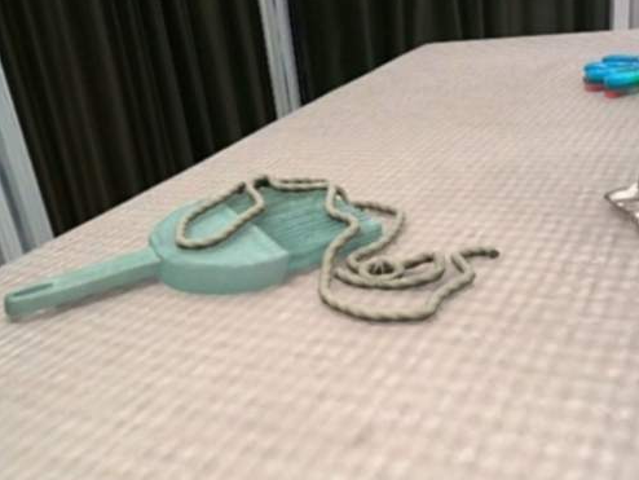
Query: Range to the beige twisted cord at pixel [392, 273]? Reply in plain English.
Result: The depth at the beige twisted cord at pixel [392, 273] is 32.6 cm.
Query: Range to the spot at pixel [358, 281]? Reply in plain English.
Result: The depth at the spot at pixel [358, 281] is 33.0 cm.
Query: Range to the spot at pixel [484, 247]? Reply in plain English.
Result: The depth at the spot at pixel [484, 247] is 34.1 cm.
